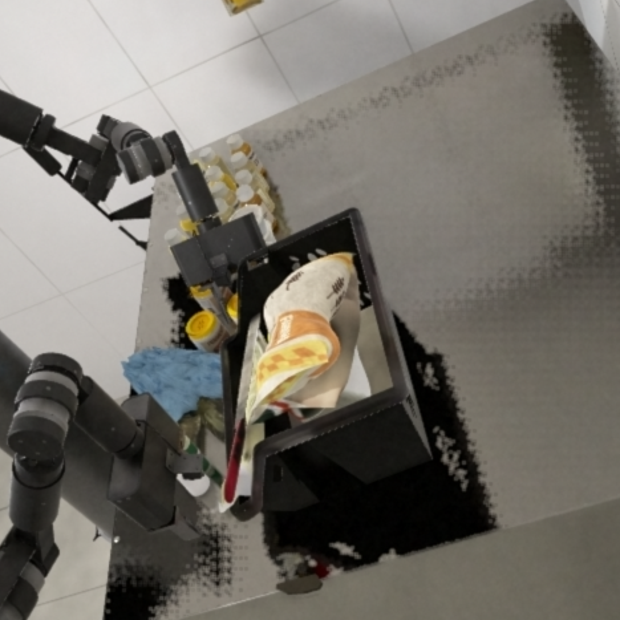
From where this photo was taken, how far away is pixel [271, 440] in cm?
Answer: ~106 cm.
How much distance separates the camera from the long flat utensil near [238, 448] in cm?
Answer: ~114 cm.
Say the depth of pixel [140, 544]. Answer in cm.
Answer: ~130 cm.
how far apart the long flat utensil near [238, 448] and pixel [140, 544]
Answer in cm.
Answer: ~28 cm.
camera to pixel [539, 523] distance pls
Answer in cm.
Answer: ~106 cm.
